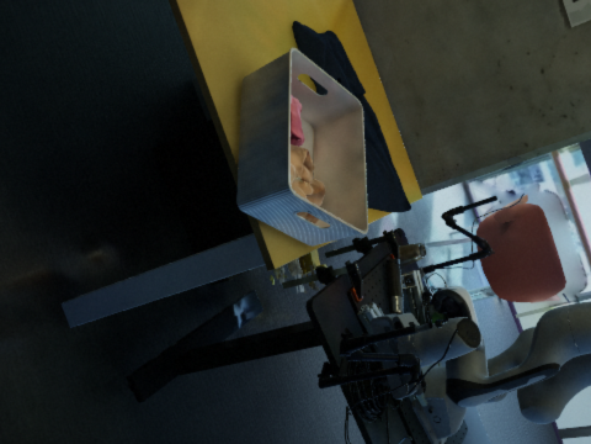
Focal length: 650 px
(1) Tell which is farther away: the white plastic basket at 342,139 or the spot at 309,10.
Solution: spot at 309,10
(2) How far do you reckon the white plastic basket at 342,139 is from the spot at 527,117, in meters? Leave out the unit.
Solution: 0.68
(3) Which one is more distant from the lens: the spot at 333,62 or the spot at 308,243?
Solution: spot at 333,62
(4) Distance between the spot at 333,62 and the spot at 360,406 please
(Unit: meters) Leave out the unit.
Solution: 0.95
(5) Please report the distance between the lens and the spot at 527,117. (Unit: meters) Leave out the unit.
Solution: 1.99
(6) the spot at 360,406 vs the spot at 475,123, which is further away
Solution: spot at 475,123
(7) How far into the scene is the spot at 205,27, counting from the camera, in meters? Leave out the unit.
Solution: 1.53
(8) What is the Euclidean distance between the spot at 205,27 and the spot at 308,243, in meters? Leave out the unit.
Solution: 0.56
